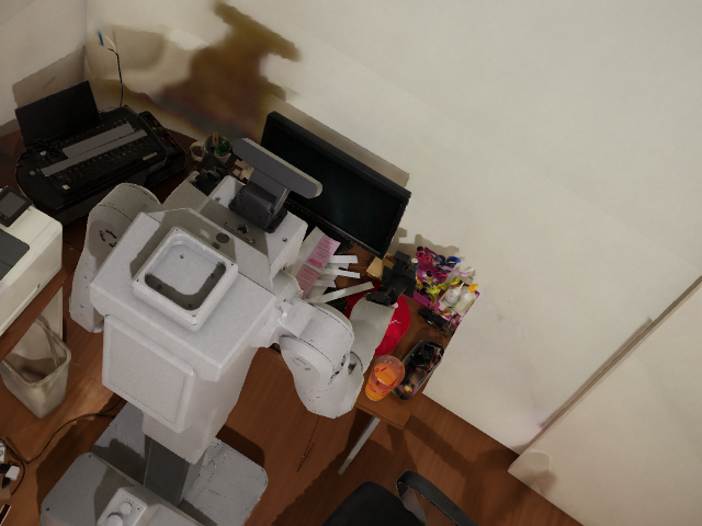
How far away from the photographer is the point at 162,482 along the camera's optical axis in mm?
2683

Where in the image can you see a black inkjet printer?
(45, 123)

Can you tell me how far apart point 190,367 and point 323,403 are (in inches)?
18.01

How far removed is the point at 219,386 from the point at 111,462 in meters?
1.04

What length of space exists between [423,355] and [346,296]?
0.28m

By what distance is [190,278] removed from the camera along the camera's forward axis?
1573 mm

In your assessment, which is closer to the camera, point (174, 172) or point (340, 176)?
point (340, 176)

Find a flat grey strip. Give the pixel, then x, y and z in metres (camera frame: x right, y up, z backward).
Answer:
[108,136], at (-0.674, 0.351, -2.647)

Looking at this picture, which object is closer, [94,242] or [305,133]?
[94,242]

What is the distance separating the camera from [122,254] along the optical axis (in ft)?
5.18

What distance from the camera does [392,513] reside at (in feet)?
8.77

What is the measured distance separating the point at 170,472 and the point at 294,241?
1093 millimetres

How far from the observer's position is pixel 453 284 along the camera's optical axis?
8.988ft

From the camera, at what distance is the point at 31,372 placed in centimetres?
314.0

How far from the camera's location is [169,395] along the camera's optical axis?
1700 mm

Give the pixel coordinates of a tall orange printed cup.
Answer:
[385, 367]

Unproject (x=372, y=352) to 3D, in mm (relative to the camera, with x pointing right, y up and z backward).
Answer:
(53, -220, -2348)

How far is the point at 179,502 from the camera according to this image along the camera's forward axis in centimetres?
278.0

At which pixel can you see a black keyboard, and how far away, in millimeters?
(78, 175), 2560 millimeters

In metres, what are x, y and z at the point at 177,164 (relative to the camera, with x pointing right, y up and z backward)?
(-0.503, 0.284, -2.762)

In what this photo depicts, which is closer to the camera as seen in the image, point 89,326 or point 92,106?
point 89,326
